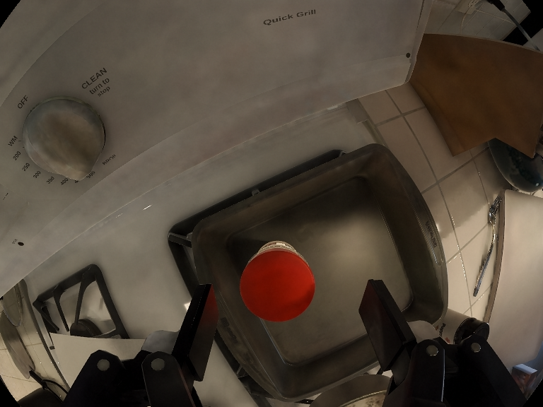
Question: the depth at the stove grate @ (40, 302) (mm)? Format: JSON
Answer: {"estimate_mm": 249}

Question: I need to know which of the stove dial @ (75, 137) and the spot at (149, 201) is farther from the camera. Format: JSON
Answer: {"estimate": "spot at (149, 201)"}

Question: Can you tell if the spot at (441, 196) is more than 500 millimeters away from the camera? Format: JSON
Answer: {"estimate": false}

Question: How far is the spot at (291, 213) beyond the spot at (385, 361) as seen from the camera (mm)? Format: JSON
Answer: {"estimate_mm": 177}

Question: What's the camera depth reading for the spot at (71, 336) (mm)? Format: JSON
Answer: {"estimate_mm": 221}

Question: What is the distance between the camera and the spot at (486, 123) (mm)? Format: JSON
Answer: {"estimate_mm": 175}

